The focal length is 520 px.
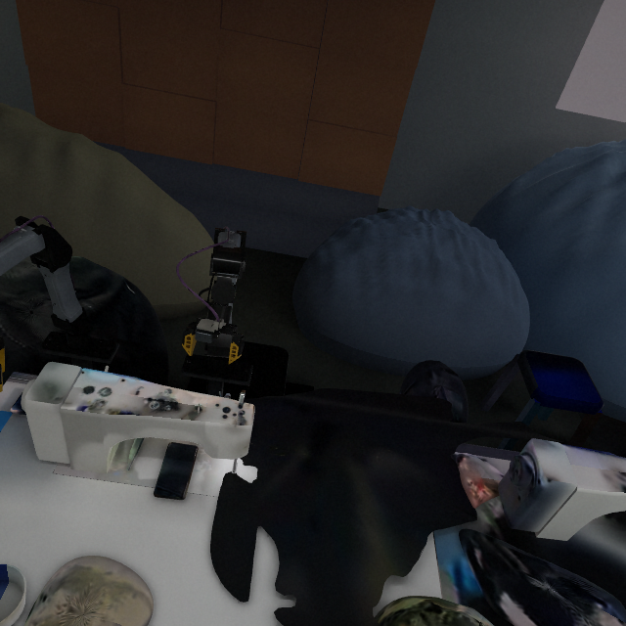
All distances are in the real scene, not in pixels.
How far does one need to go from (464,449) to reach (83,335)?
116.3 centimetres

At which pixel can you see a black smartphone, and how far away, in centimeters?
(179, 463), 132.7 centimeters

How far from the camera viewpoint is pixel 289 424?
147.6 cm

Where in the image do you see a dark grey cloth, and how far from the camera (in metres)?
(380, 485), 1.316 metres

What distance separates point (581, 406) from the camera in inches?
88.83

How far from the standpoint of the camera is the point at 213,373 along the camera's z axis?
155.7cm

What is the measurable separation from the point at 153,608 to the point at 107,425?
1.287 ft

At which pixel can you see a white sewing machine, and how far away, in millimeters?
[107, 417], 1148 millimeters

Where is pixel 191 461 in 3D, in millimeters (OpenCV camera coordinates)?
(-315, 383, 1337)

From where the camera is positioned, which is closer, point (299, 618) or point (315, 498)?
point (299, 618)

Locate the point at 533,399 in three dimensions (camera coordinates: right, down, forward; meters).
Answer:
(0.971, 0.381, 2.277)

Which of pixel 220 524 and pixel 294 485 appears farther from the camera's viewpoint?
pixel 294 485

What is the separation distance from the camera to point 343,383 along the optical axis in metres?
2.72

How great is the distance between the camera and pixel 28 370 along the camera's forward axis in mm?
1681

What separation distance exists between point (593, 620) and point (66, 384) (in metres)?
1.31

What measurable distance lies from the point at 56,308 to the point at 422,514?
1108 mm

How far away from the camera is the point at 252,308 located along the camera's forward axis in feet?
10.08

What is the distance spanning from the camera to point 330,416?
153.3cm

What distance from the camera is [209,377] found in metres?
1.56
